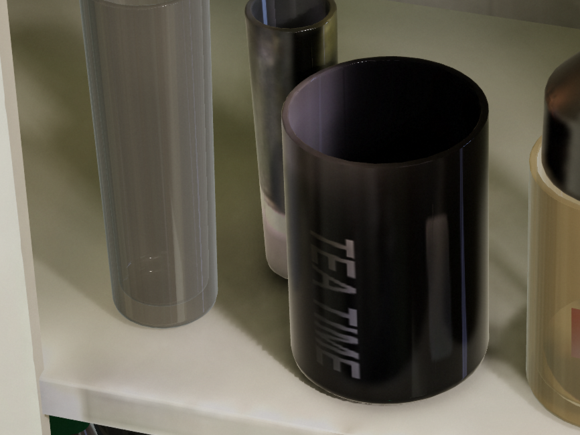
The breadth of the black mug @ (410, 268) is about 8 cm.
Straight-line distance, the black mug @ (410, 268) to the tall glass @ (146, 84): 12 cm.
At full length, the black mug @ (410, 268) measures close to 13 cm.
